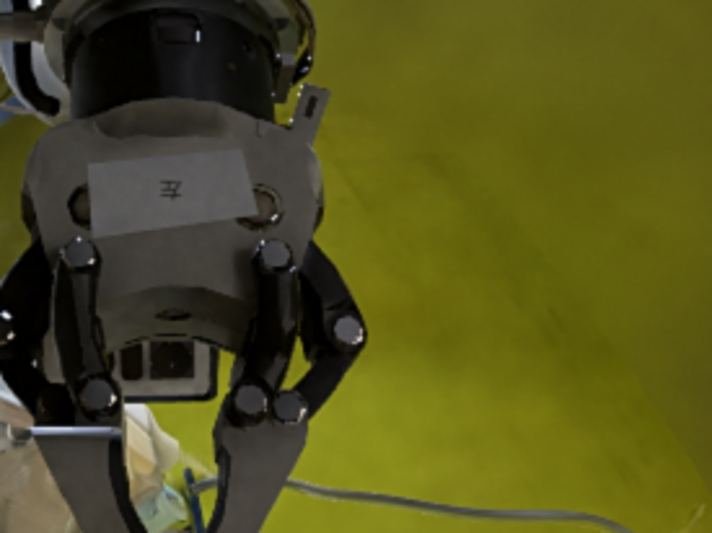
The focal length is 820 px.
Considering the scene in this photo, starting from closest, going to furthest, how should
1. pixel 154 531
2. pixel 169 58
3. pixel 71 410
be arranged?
pixel 71 410, pixel 169 58, pixel 154 531

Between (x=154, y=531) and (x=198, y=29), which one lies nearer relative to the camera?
(x=198, y=29)

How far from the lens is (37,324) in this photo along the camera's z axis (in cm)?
18.7

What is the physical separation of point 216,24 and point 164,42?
0.015 m

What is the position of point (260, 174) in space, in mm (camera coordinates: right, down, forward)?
(-23, -23, 200)

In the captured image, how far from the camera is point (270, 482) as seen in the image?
0.178 metres

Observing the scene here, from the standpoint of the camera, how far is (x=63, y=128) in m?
0.193

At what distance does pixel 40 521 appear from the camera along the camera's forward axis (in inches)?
15.42

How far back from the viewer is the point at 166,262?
18.5 centimetres

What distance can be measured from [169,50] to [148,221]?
1.77 inches

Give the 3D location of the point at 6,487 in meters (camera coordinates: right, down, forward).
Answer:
(-0.178, 0.114, 0.383)

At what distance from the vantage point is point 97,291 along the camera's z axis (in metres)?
0.177

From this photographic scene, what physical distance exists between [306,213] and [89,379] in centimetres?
6.6

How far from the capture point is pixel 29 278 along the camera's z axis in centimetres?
18.2

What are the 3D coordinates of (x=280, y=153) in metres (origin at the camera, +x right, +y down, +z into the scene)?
(-0.018, -0.028, 0.204)

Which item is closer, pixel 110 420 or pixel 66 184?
pixel 110 420

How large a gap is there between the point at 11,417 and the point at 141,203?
212 millimetres

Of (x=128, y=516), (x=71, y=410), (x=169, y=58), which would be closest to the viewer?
(x=128, y=516)

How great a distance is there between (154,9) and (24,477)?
27.9cm

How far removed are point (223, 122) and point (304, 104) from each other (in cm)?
4.4

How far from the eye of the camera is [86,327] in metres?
0.168

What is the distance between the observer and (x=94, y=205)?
0.186 m

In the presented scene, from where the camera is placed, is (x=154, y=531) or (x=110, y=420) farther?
(x=154, y=531)
